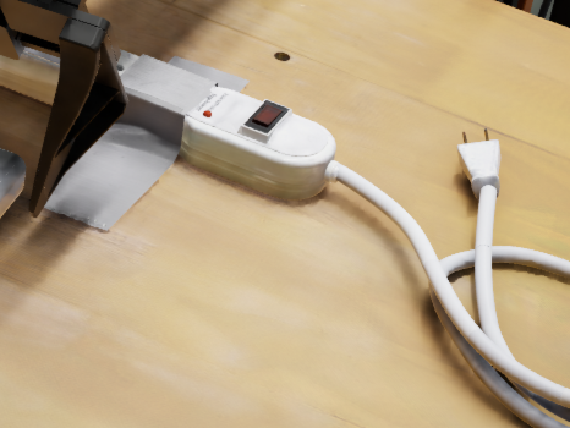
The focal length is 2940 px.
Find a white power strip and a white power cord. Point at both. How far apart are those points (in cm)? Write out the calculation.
White power strip: pixel (214, 130), depth ≈ 161.7 cm
White power cord: pixel (486, 176), depth ≈ 162.9 cm
Offset across the image ≈ 15.3 cm
Depth offset = 162.9 - 161.7 = 1.2 cm
Straight-line distance = √(offset across the image² + depth offset²) = √(15.3² + 1.2²) = 15.3 cm
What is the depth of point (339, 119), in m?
1.697
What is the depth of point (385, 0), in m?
1.817
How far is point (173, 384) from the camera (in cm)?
147.1
